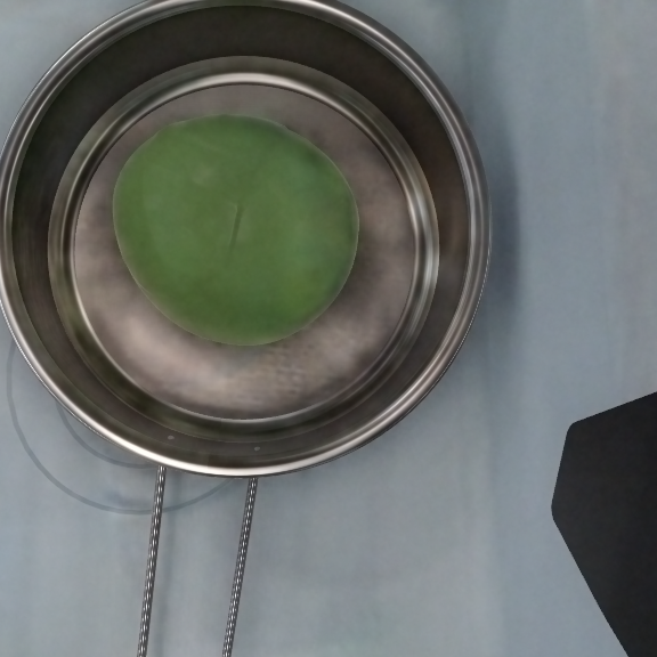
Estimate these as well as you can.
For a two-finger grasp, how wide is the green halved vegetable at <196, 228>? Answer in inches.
Approximately 2.0 in
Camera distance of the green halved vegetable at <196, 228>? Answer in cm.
Approximately 14.0 cm
